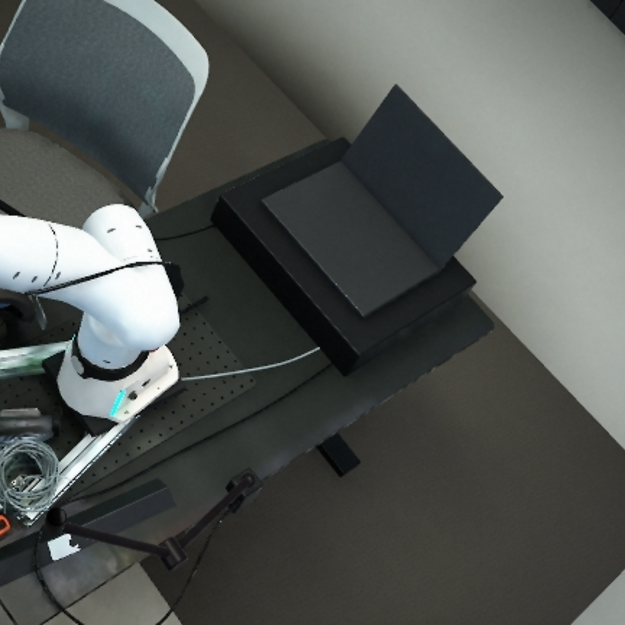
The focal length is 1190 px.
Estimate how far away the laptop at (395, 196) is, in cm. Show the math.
Actual span: about 37.6 cm
Edge pixels: (315, 266), (455, 144)
Span in the image = sqrt((455 - 315)^2 + (266 - 144)^2) = 186 px
Depth = focal length * actual span / span in the image = 1190 * 37.6 / 186 = 240.6 cm
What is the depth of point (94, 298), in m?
1.781
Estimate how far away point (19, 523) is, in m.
2.019
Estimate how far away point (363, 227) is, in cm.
250.7
